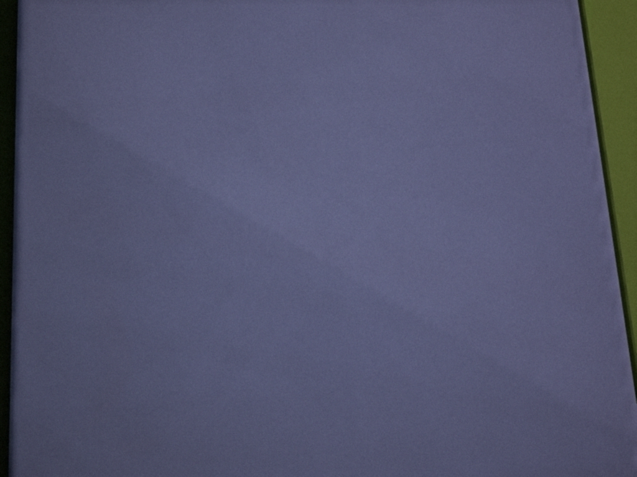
Depth estimate for point <205, 66>, please.

52.2cm

Point <296, 71>: less than 30cm from camera? True or false?

false

Work out how far point <19, 392> is from the camera's viewpoint.

47.4cm

Please report the distance between the lens and point <255, 280>.

49.2cm

